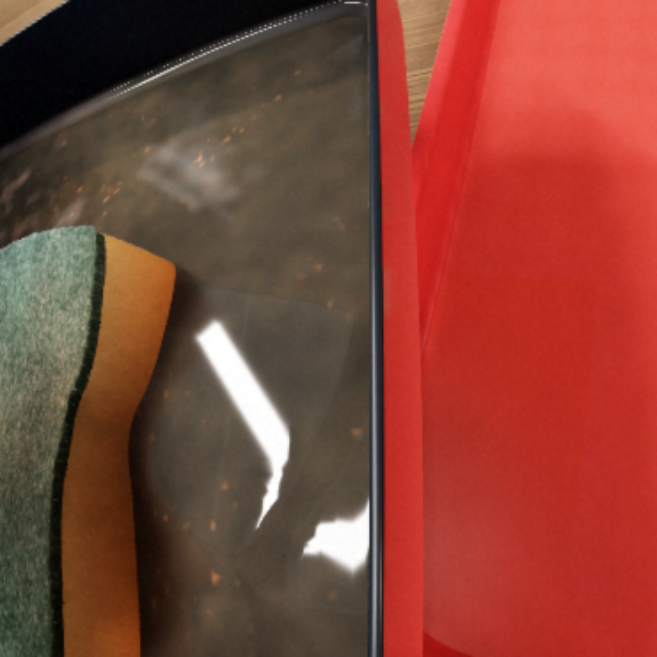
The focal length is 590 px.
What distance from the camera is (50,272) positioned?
115 millimetres

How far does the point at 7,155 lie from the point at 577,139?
0.668 feet

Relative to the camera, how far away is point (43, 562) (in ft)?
0.30

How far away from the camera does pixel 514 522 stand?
5.46 inches

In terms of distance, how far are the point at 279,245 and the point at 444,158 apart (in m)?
0.08

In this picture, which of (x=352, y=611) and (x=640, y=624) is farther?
(x=640, y=624)

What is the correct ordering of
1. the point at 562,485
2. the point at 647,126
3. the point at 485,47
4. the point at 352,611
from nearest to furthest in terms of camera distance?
the point at 352,611 → the point at 562,485 → the point at 647,126 → the point at 485,47

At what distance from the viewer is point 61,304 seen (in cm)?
11.2

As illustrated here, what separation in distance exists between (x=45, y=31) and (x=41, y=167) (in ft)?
0.15

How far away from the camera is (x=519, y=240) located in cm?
16.6

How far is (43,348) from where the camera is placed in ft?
0.37

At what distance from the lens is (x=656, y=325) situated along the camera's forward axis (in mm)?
140

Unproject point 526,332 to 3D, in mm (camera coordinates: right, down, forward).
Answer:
(54, 1, 155)

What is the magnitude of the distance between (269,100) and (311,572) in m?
0.11

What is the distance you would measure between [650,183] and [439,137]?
6.7 centimetres

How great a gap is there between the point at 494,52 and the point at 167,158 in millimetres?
127

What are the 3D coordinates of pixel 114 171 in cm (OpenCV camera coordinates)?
(-6.2, -4.6, 16.0)

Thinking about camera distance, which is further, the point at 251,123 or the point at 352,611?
the point at 251,123

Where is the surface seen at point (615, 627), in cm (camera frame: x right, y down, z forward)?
(7.0, 7.2, 11.8)

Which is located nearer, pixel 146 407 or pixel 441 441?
pixel 146 407

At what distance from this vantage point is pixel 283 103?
0.14 meters

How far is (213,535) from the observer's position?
10.2cm

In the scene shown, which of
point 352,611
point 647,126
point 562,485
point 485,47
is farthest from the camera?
point 485,47
